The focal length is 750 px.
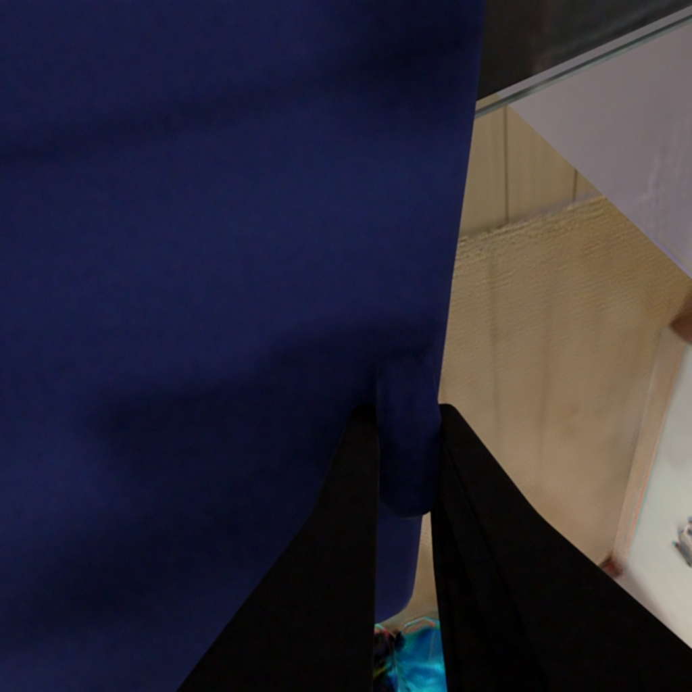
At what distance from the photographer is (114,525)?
0.115 metres

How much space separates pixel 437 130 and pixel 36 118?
1.54 inches

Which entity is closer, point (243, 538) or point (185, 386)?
point (185, 386)

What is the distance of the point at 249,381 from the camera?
0.100m

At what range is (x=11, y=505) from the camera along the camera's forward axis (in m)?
0.103

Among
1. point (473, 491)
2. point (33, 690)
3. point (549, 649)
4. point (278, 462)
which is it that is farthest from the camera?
point (33, 690)

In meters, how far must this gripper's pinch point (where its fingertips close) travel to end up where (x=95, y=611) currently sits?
0.064

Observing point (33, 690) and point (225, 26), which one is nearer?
point (225, 26)

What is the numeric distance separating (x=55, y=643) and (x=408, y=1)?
125 millimetres

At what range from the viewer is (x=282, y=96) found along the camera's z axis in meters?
0.070

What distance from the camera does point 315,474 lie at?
0.407ft

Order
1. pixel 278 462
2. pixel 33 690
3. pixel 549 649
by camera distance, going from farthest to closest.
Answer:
pixel 33 690 → pixel 278 462 → pixel 549 649

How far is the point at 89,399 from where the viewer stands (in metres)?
0.092

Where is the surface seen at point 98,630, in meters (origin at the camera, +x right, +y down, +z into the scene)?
(-0.046, 0.053, 0.139)

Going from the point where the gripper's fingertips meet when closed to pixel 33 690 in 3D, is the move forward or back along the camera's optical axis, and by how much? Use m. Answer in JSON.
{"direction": "forward", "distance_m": 0.028}

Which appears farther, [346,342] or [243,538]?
[243,538]

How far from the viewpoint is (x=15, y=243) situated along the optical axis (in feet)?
0.238

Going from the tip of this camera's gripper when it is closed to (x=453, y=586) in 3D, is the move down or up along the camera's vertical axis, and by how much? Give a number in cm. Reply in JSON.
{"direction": "down", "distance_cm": 2.0}

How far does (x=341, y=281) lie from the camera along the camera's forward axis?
91 mm

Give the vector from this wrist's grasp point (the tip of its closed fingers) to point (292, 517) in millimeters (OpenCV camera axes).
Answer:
(-18, 17, 11)

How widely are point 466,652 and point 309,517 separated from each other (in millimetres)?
35

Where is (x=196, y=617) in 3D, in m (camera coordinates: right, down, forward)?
(-0.030, 0.054, 0.148)

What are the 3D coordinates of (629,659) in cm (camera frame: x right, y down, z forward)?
(2.4, 2.6, 6.2)

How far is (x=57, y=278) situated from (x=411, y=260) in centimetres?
4.1

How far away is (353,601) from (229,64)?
50mm

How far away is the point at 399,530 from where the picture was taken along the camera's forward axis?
15.0 centimetres

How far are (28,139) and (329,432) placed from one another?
0.213 feet
